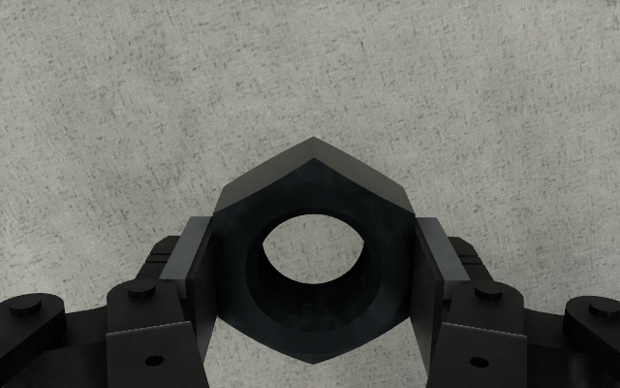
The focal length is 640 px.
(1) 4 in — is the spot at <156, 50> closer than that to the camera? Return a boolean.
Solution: false
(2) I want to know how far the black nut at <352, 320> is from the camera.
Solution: 5.9 in
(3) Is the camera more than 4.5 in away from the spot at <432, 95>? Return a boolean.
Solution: true
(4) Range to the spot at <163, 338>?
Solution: 3.5 in
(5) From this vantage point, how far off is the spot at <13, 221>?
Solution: 9.4 in
